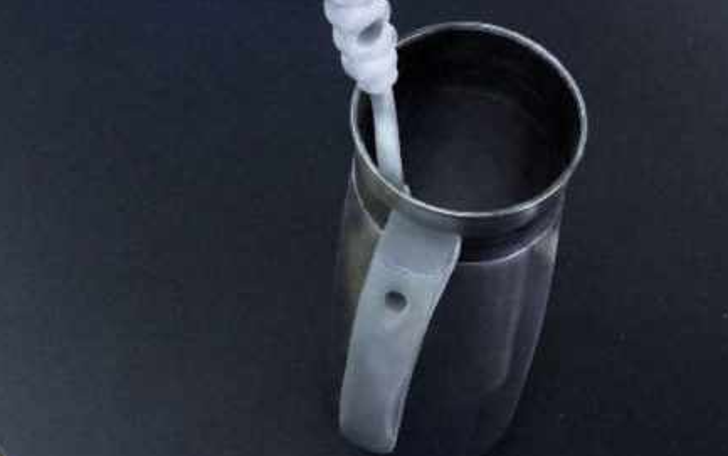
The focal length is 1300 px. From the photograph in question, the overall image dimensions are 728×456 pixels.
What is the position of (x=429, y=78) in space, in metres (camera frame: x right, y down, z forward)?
(0.025, -0.057, 0.495)

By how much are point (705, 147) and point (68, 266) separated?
35.7cm

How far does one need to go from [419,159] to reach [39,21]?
1.039 ft

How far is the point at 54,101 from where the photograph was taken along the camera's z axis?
0.73 metres

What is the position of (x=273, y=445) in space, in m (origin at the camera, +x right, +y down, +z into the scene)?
(-0.045, 0.106, 0.633)

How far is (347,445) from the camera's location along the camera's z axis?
634 mm

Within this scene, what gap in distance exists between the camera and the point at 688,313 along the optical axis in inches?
26.65

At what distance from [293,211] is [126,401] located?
0.14 meters

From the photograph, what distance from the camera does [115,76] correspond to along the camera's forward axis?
74.6 cm

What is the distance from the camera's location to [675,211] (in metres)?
0.71

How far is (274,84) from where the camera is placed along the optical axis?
2.446 ft

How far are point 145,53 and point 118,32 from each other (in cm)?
2.2

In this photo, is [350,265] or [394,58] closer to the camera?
[394,58]

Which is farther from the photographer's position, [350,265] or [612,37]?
[612,37]

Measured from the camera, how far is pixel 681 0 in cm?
78.6

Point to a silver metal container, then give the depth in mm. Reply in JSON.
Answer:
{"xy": [426, 342], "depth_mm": 512}

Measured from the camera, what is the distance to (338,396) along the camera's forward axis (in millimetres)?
612

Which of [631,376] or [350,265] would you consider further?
[631,376]
